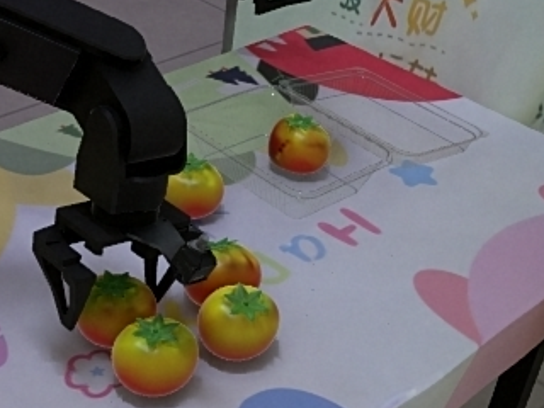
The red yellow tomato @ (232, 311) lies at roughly 86.4 cm from the camera.
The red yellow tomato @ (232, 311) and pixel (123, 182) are 16.0 cm apart.
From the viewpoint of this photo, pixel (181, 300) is 96.4 cm away.
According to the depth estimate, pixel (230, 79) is 137.7 cm from the camera.
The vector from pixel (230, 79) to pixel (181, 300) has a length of 49.1 cm.
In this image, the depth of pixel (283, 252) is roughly 105.0 cm.
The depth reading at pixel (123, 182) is 78.3 cm.
